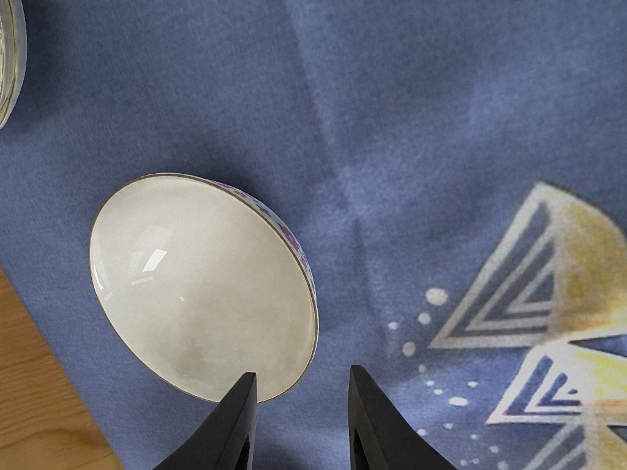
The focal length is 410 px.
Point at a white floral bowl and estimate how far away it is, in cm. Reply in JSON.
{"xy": [221, 268], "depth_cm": 17.6}
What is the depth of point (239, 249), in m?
0.169
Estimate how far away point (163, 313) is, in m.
0.176
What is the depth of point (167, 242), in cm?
17.1
